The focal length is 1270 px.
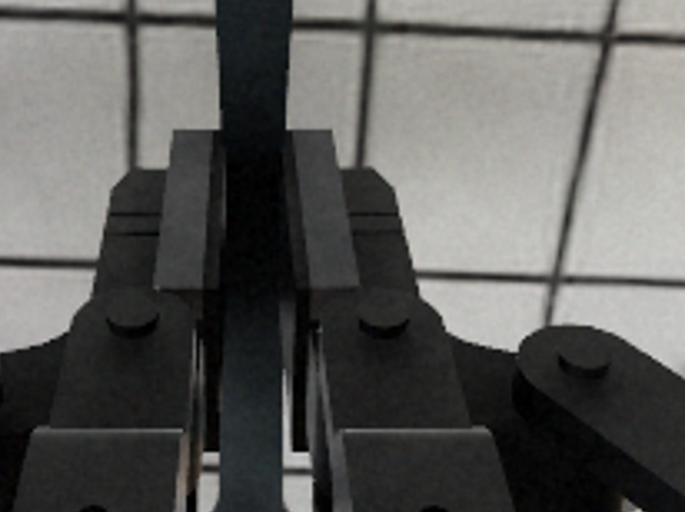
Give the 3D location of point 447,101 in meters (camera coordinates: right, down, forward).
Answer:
(0.017, -0.026, 0.212)

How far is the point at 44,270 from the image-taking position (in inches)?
8.89

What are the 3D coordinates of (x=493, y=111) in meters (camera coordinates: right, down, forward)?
(0.025, -0.024, 0.214)

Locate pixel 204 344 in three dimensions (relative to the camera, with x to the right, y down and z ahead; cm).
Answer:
(-1.4, 0.9, 13.3)

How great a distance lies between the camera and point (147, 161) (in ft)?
0.70

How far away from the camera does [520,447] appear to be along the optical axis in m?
0.12

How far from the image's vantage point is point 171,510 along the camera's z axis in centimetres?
9.5

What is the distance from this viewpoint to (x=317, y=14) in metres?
0.20

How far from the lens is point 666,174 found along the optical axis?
224 millimetres

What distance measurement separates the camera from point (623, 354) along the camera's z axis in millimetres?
122

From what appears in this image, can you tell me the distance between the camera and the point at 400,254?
0.469 ft

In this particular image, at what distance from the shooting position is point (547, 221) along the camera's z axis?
227 mm
